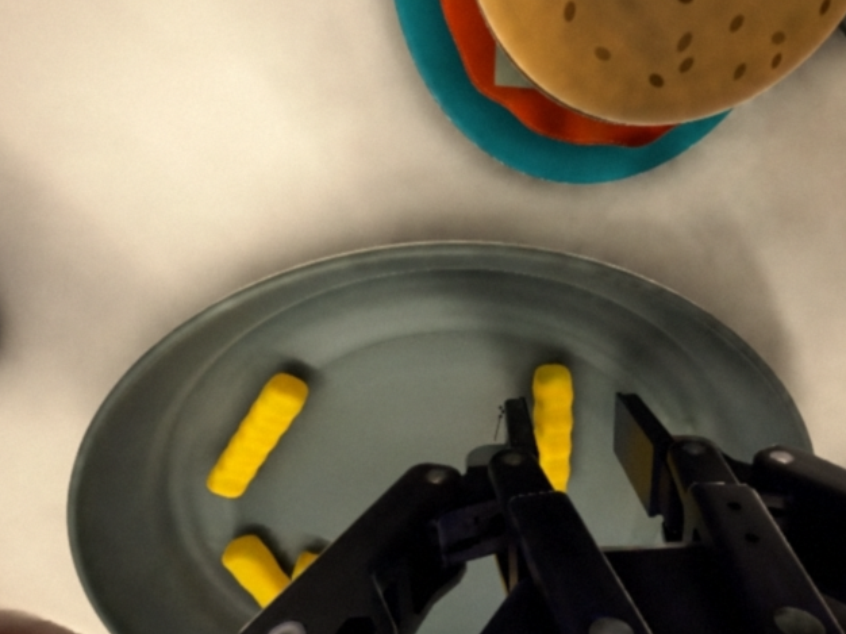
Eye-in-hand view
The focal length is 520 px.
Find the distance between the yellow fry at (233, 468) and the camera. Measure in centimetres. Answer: 18
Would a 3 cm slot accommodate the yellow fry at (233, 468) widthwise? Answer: Yes
